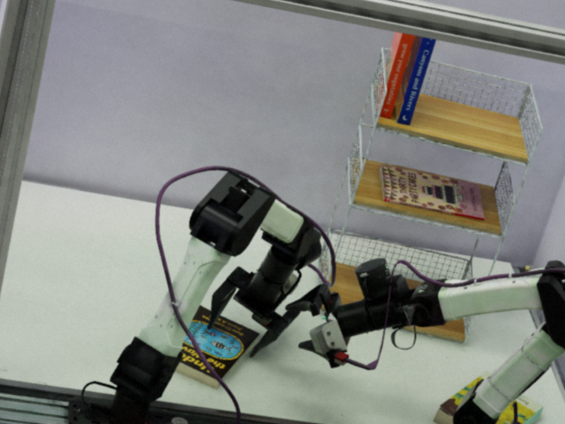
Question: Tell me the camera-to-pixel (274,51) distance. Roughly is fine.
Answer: 381 centimetres

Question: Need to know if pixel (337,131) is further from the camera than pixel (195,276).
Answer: yes

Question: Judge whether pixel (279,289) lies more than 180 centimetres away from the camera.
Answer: yes

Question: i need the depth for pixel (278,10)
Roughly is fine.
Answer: 377 centimetres

